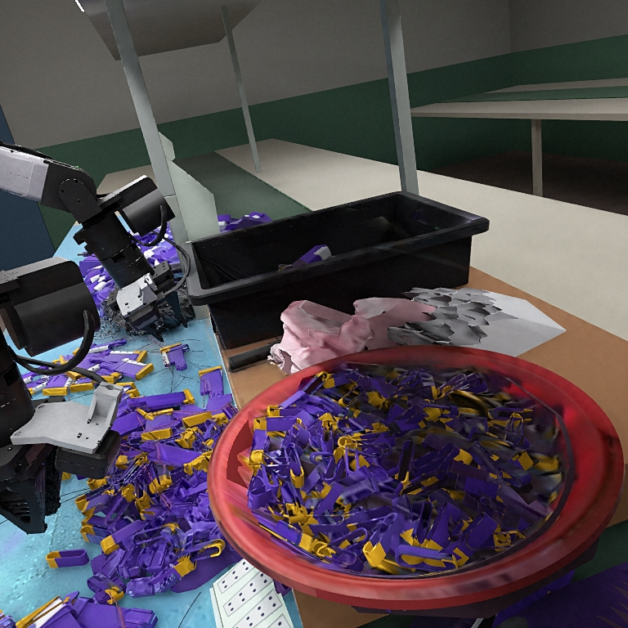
Query: Would you say the red basin near (x=604, y=477) lies more than 90 cm from where the camera is? Yes or no?
Result: no
Query: How far does the spot at (x=414, y=578) lie from the point of view of this shot? A rough figure will do.
Result: about 34 cm
Query: The spot at (x=528, y=309) and the spot at (x=401, y=121): how much farther off is the second one? A rough figure will do.
Result: about 33 cm
Query: farther from camera: the spot at (x=256, y=623) than the spot at (x=311, y=432)? Yes or no?
Result: no
Query: What's the depth of the spot at (x=278, y=244) in this frame? A rough figure will do.
Result: about 102 cm
Query: How far does the camera sit from the spot at (x=452, y=183)? A rough figure will do.
Result: about 173 cm
Query: How far do you reckon the spot at (x=452, y=183) is from the red basin near (x=604, y=477)? A rough figure will do.
Result: about 147 cm
